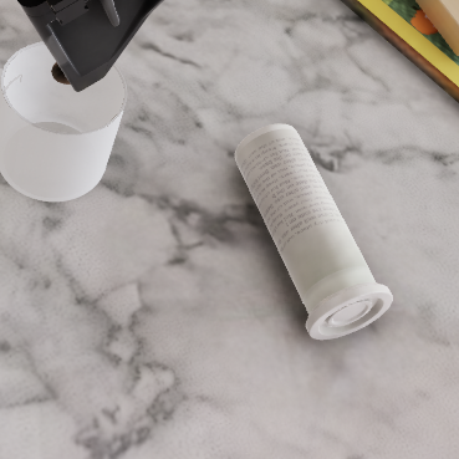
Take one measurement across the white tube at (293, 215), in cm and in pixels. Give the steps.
Real span ≈ 2.8 cm
Edges: (268, 229), (331, 197)
Span in pixels = √((331 - 268)² + (229 - 197)²) = 71 px
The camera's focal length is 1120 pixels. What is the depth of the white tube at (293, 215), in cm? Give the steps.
Distance from the camera = focal length × real span / span in pixels = 1120 × 2.8 / 71 = 44.2 cm
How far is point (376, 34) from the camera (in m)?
0.550
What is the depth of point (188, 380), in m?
0.414
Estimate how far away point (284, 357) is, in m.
0.429
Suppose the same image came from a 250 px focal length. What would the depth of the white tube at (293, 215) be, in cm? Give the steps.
Distance from the camera = focal length × real span / span in pixels = 250 × 2.8 / 71 = 9.9 cm
